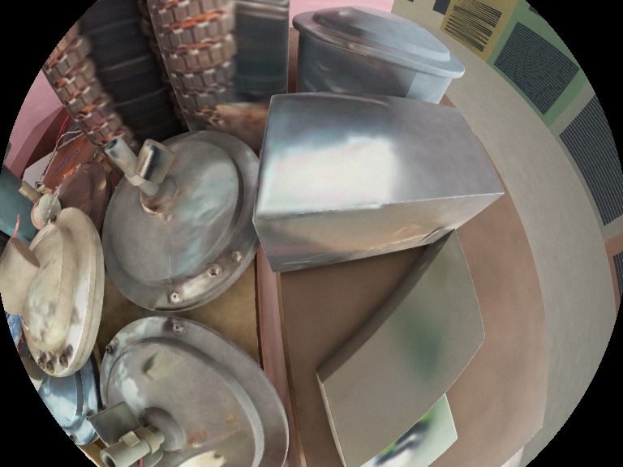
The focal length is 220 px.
Of the round grey metal disc at [195, 251] and the silver metallic box at [398, 179], which sits deeper in the scene? Answer: round grey metal disc
In this picture, how far from the camera is the grey carton at [395, 362], in m? Answer: 0.141
ok so point [182, 109] and point [229, 272], which one is further away from the camera in this shot Answer: point [182, 109]
What distance is point [243, 277] from the camera at, in m? Answer: 0.203
Under 0.07 m from the camera, point [185, 329]? Answer yes or no. Answer: no
What's the camera depth reading for point [411, 345], in m? Answer: 0.147
Find the depth of point [255, 387]. (Unit: m) Answer: 0.129
